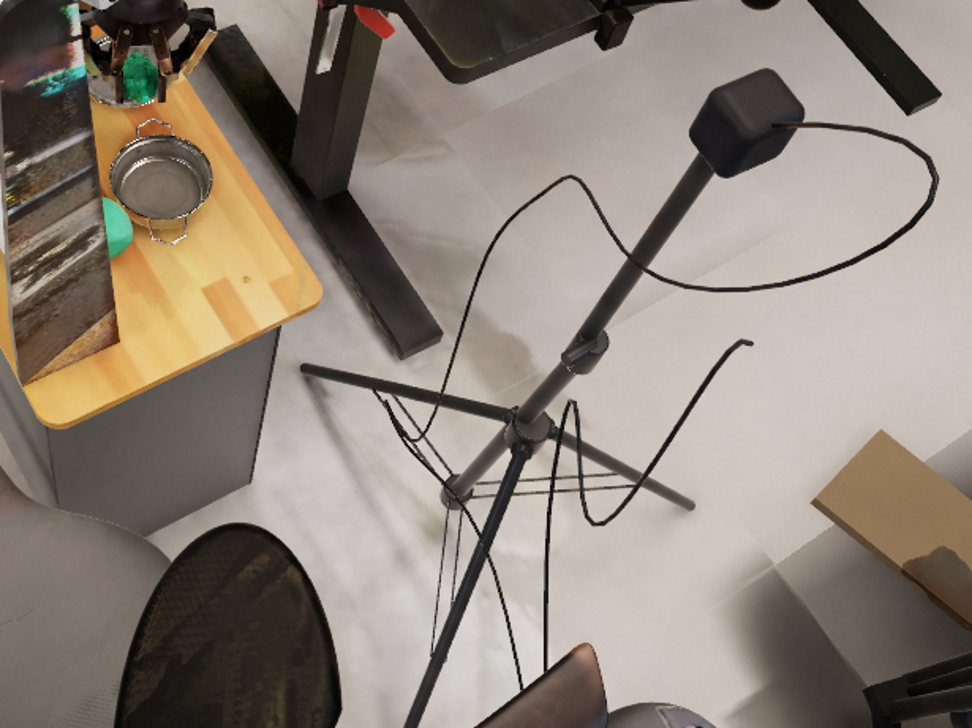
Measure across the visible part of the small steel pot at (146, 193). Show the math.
Actual size: about 9.9 cm
Opposite edges: (120, 150), (198, 212)
Size in the image = sqrt((198 - 120)^2 + (212 - 150)^2) = 100 px
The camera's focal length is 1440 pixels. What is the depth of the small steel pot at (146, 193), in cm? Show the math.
Depth = focal length * actual size / size in the image = 1440 * 9.9 / 100 = 142.6 cm
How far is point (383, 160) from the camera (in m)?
2.184
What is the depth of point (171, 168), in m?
1.442
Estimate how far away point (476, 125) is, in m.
2.241
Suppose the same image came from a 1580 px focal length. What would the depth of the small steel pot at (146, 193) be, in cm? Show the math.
Depth = focal length * actual size / size in the image = 1580 * 9.9 / 100 = 156.4 cm
